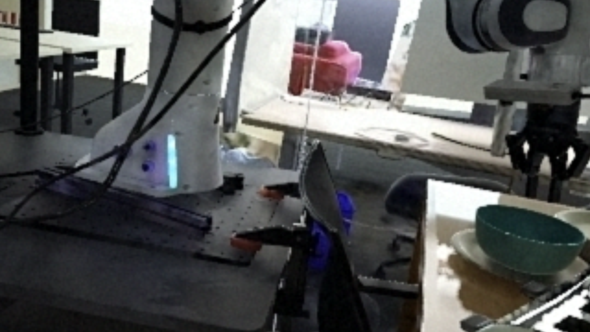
Judging from the image, how far is the teal bowl @ (548,246) from pixel (19,257) (cm)? Roughly is fine.
=> 74
Judging from the image, how far is pixel (432,279) from pixel (165,235) (cm)? Roughly is fine.
=> 41
Judging from the image, how far is pixel (578,314) from pixel (284,331) (cm)? Roughly is fine.
=> 43
Judging from the image, how far is pixel (277,273) from pixel (37,260) (cm)? Roughly is fine.
=> 29
distance camera pixel (432,279)
[cm] Roughly is fine.
=> 91
Camera-to-teal bowl @ (548,246) range (cm)? Roughly is fine.
=> 91
